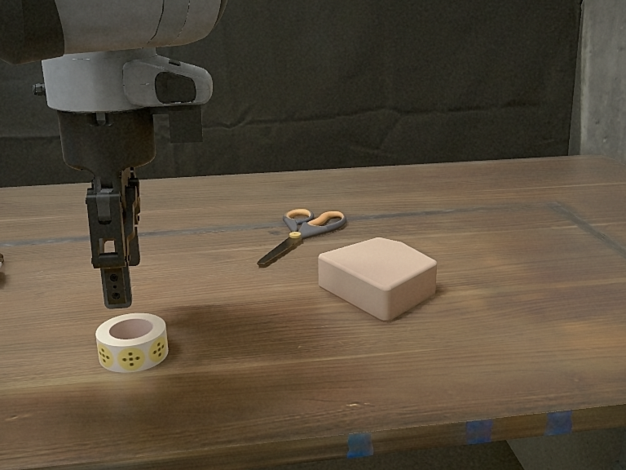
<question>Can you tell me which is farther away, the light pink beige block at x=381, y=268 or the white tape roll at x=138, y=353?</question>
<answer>light pink beige block</answer>
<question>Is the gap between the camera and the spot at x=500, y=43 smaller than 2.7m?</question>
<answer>yes</answer>
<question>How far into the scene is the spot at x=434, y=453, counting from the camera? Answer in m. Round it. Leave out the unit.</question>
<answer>1.9</answer>
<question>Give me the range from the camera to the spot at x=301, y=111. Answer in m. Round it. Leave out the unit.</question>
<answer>1.3</answer>
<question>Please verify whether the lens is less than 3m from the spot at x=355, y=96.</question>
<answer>yes</answer>
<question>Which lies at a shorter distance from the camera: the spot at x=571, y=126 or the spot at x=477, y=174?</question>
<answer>spot at x=477, y=174</answer>
